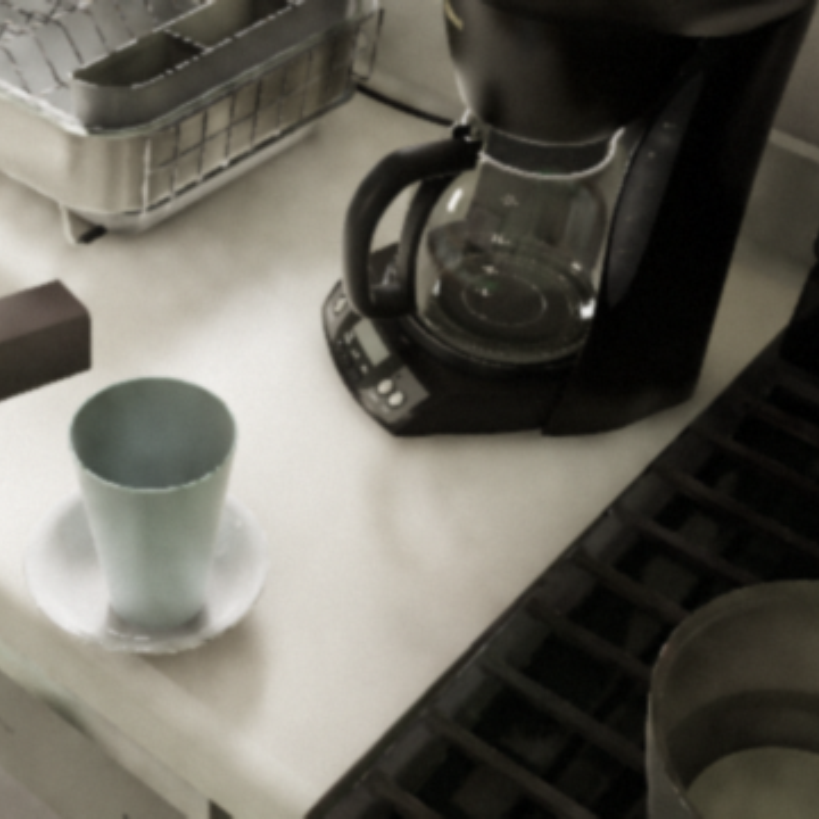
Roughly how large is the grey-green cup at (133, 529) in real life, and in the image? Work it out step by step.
Actual span ~ 13.8 cm
Opposite edges: (116, 614), (164, 378)
Span in the image = sqrt((164 - 116)**2 + (614 - 378)**2) = 241 px
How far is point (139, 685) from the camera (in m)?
0.826
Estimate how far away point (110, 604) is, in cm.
86.0
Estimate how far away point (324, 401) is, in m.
1.011
